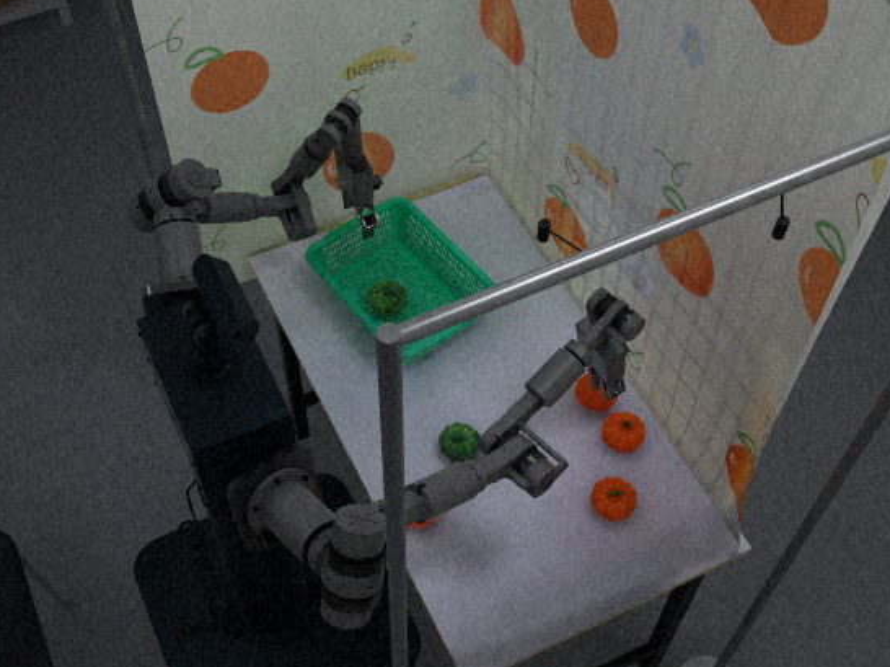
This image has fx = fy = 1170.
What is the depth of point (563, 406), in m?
2.326
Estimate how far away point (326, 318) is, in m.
2.467
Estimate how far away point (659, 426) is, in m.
2.294
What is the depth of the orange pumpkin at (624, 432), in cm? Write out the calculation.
True span: about 8.3 cm
Opposite edges: (601, 432), (645, 432)
Span in pixels = 645 - 601 = 44 px
Depth = focal length * true span / span in pixels = 1170 * 8.3 / 44 = 220.7 cm
